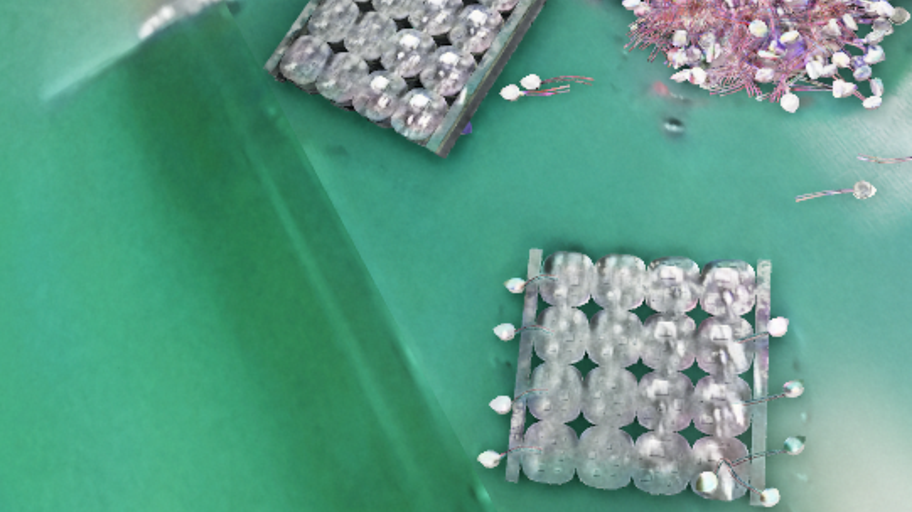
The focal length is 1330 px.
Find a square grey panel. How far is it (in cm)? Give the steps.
Pixel: (729, 408)
Opposite edges: (517, 358), (802, 386)
Size in pixels = sqrt((802 - 517)^2 + (386 - 358)^2) = 286 px
Actual size: about 12.0 cm
Distance = focal length * actual size / size in pixels = 1330 * 12.0 / 286 = 55.8 cm
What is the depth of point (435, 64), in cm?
65.4
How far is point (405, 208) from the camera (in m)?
0.643
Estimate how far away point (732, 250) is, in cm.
58.9
